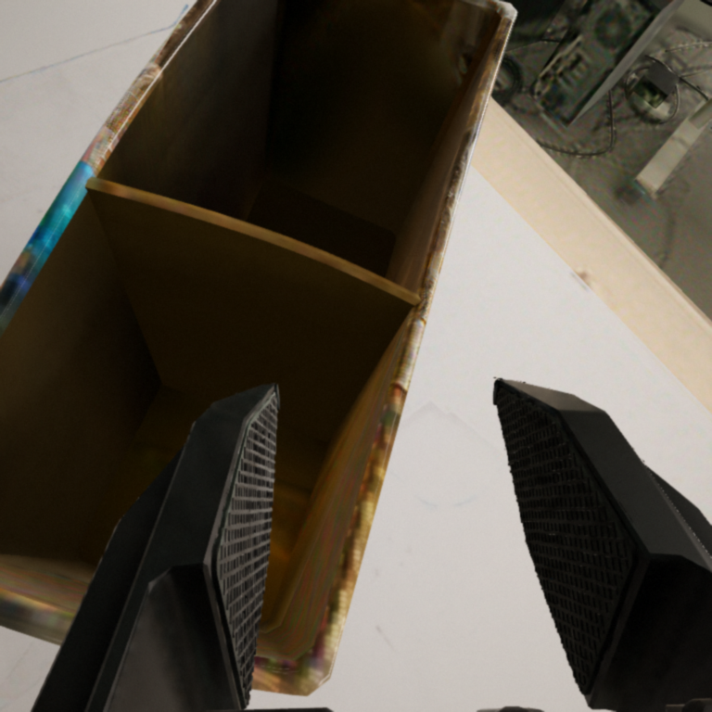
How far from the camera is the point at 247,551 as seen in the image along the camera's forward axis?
70 millimetres

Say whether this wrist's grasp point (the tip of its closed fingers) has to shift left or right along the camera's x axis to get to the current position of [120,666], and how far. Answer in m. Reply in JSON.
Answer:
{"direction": "left", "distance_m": 0.024}

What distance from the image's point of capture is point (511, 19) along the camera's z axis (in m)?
0.221

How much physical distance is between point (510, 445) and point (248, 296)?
0.371 ft

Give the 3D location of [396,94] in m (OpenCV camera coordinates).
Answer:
(0.020, -0.131, 0.269)

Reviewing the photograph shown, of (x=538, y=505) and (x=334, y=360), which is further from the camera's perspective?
(x=334, y=360)

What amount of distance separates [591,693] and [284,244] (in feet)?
0.411

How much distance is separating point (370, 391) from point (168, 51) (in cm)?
12.8

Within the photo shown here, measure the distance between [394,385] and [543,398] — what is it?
6.6cm

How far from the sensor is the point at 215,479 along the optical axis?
6.4 centimetres

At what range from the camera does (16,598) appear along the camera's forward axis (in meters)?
0.107

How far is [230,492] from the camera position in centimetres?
6.4

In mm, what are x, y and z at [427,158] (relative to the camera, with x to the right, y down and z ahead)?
(40, -110, 299)

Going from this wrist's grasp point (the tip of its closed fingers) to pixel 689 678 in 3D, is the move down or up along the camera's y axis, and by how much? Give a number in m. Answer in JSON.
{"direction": "down", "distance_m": 0.026}

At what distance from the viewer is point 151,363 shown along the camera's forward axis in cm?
25.6

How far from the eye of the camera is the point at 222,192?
26.7 centimetres

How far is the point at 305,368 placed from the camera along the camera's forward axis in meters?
0.220

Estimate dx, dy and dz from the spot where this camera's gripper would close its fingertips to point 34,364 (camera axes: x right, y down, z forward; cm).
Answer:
(-9.3, -0.4, 4.2)

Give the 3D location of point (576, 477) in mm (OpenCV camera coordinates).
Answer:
(28, 15, 68)

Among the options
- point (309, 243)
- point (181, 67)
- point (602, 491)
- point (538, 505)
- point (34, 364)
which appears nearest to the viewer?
point (602, 491)

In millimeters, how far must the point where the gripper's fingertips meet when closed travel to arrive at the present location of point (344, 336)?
84

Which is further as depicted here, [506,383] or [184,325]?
[184,325]

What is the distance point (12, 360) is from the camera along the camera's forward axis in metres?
0.136

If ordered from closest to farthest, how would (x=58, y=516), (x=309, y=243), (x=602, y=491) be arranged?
(x=602, y=491), (x=58, y=516), (x=309, y=243)

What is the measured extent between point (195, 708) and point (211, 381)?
0.677 feet

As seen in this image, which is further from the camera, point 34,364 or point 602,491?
point 34,364

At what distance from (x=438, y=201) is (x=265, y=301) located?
7.2 centimetres
